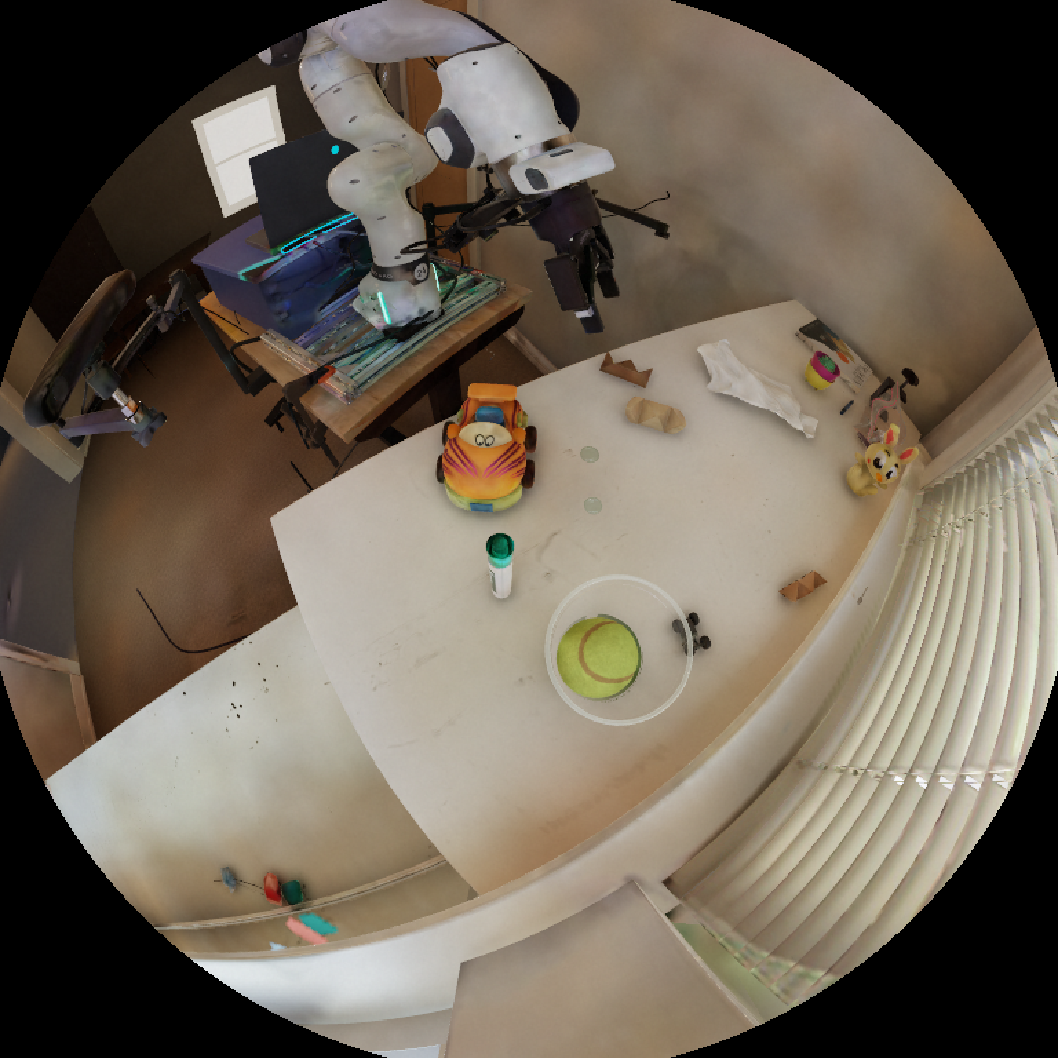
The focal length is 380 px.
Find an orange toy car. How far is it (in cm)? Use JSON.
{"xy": [482, 474], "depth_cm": 32.8}
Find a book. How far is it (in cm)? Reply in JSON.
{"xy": [816, 342], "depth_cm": 54.9}
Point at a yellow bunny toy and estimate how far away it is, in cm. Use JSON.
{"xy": [863, 480], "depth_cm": 38.8}
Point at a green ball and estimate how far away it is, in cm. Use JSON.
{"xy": [602, 653], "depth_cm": 25.3}
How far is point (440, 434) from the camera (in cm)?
40.4
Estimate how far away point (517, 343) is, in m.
1.973
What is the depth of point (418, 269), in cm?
59.0
